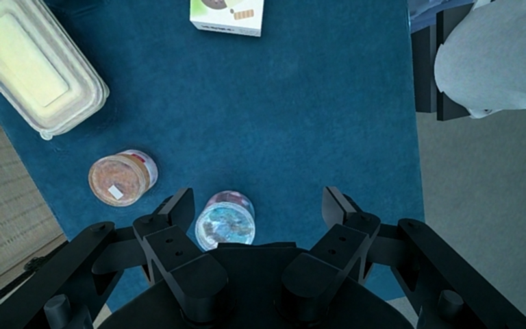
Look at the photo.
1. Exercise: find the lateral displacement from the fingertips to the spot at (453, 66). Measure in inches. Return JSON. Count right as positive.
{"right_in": 11.6}
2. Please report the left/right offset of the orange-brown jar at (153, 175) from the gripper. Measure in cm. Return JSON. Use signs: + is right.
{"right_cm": -18.9}
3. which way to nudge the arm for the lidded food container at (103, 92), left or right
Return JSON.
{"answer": "left"}
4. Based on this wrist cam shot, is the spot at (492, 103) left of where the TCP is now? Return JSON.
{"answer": false}
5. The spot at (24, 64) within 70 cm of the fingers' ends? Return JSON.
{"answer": true}
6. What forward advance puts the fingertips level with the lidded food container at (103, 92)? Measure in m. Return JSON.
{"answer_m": 0.203}
